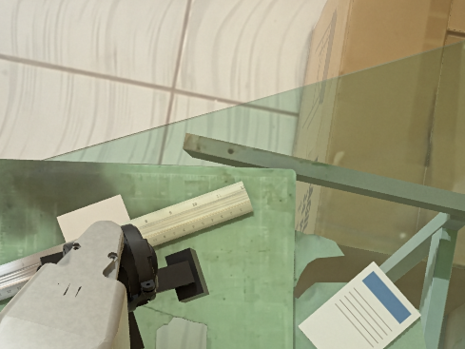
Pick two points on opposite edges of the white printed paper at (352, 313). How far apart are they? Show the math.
Physical span ≈ 7.0 cm
Opposite edges: (335, 293), (383, 348)
Span in pixels = sqrt((383 - 335)^2 + (348 - 293)^2) = 73 px
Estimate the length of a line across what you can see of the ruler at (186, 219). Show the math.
Physical span ≈ 3.1 cm
Opposite edges: (181, 202), (191, 232)
Span in pixels = sqrt((191 - 181)^2 + (232 - 202)^2) = 32 px
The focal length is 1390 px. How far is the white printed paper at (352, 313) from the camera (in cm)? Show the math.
Distance = focal length * physical span / span in pixels = 1390 * 7.0 / 73 = 133.3 cm
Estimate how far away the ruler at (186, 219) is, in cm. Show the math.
Distance = focal length * physical span / span in pixels = 1390 * 3.1 / 32 = 134.7 cm
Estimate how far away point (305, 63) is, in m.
2.175
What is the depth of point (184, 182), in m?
1.364
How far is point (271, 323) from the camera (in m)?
1.346
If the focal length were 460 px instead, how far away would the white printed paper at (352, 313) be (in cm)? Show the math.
Distance = focal length * physical span / span in pixels = 460 * 7.0 / 73 = 44.1 cm
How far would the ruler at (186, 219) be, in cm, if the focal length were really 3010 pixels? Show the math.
Distance = focal length * physical span / span in pixels = 3010 * 3.1 / 32 = 291.6 cm
